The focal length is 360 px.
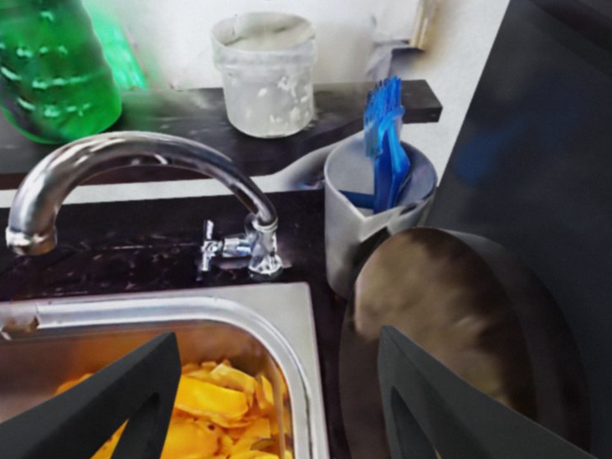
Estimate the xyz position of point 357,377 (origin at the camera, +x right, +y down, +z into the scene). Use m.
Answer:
(0.042, 0.120, 0.292)

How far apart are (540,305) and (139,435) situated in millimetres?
179

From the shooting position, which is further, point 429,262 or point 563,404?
point 429,262

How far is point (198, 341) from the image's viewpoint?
399 millimetres

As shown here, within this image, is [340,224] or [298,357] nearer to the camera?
[340,224]

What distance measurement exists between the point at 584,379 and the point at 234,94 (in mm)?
294

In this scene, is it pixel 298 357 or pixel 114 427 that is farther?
pixel 298 357

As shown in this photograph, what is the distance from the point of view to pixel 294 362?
1.170ft

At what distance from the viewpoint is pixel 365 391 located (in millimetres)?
278

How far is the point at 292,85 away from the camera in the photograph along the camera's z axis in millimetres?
296

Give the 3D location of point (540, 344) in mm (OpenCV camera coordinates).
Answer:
(105, 51, 161)

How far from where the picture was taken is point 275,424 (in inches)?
15.73

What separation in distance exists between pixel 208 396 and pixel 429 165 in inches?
13.73

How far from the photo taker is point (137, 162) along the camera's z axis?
215 mm

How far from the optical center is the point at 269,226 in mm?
352

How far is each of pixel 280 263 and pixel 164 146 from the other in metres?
0.222

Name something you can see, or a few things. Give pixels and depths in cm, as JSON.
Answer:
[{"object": "blue brush", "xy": [378, 103], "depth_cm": 22.9}, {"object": "translucent plastic container", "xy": [278, 104], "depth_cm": 30.1}, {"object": "chrome sink tap", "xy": [258, 246], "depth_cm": 36.8}, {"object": "fruit slice", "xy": [213, 405], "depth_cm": 40.9}]

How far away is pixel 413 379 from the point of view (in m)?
0.067
